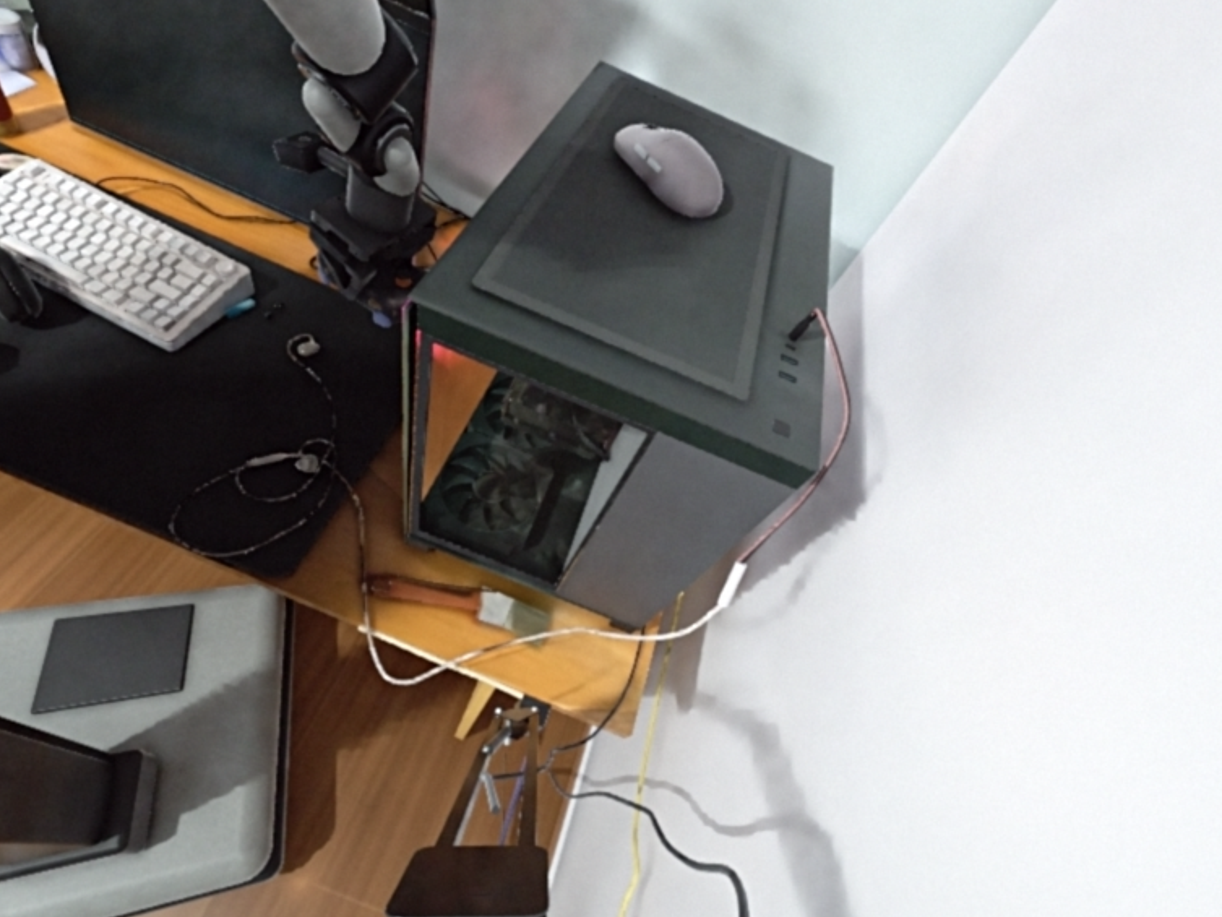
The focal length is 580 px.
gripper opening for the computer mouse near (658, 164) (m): 0.055
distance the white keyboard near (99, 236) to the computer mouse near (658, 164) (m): 0.708
